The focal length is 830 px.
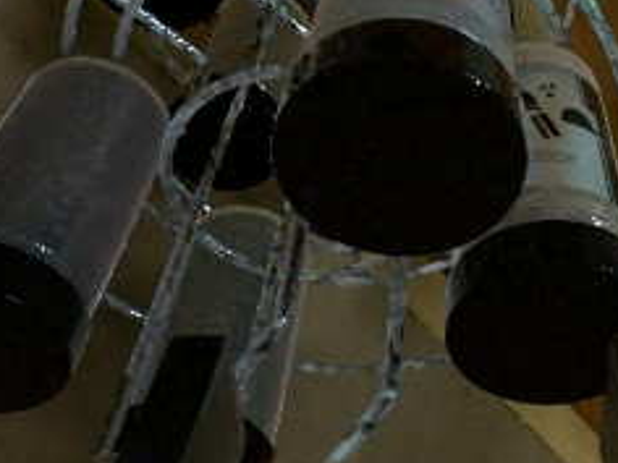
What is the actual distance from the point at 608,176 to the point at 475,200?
0.172 feet

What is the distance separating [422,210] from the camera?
0.490ft

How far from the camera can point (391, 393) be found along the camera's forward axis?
6.14 inches

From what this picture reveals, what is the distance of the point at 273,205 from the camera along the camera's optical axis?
0.390 metres

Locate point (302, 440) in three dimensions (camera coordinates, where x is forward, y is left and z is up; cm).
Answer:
(34.9, 0.0, -8.4)

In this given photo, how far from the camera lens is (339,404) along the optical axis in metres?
0.375

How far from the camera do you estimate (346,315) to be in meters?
0.402

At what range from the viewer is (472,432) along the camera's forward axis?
1.480 feet

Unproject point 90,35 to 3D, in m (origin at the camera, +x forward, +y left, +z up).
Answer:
(0.340, 0.084, 0.078)

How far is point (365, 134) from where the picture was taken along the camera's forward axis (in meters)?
0.140

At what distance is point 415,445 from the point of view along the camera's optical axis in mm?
407
